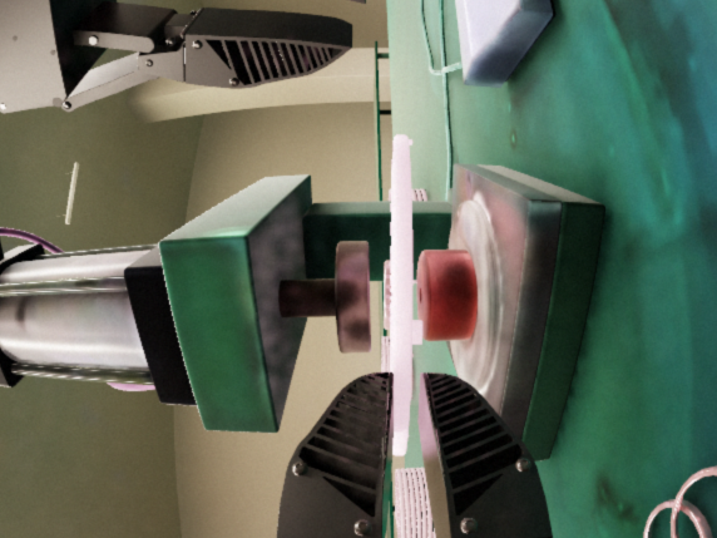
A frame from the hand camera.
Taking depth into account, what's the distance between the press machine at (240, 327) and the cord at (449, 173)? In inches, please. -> 11.4 inches.
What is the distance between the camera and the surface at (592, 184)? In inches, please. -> 5.5 inches.
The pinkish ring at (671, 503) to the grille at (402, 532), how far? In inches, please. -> 19.3 inches.
